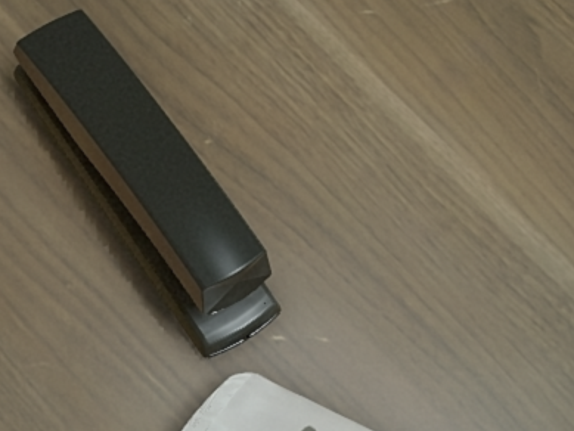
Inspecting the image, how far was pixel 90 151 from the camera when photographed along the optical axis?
18.66 inches

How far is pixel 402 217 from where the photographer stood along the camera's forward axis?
51.0 centimetres

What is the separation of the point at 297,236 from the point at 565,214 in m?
0.117

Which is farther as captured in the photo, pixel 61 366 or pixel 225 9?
pixel 225 9

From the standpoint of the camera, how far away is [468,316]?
49.4 centimetres

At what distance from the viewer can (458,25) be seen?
551mm

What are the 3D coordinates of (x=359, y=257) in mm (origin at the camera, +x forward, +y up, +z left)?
(501, -18, -30)

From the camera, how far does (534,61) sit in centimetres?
54.5

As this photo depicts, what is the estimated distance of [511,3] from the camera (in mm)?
557

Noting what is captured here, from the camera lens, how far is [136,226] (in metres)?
0.487

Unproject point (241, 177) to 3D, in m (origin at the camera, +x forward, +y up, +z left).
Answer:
(0.513, 0.016, 0.020)

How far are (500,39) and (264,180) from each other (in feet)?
0.434

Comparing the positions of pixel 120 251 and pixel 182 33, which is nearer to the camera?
pixel 120 251

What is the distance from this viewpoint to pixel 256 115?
525 millimetres

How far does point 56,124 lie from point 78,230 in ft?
0.153

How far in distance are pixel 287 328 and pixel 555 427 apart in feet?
0.377
